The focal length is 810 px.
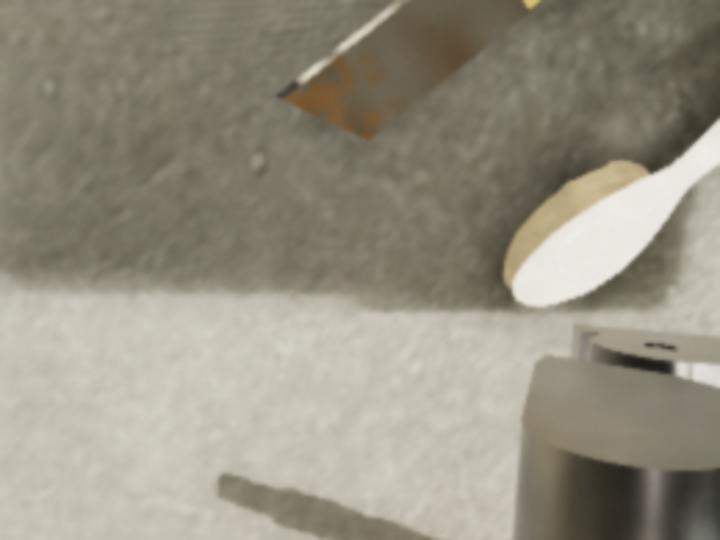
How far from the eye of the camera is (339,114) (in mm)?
156

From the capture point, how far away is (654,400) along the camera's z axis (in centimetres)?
5.8

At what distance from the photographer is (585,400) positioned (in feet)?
0.187

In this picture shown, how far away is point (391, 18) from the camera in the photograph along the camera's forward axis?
153 mm

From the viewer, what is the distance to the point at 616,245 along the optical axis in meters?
0.154

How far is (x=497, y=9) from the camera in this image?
156 millimetres
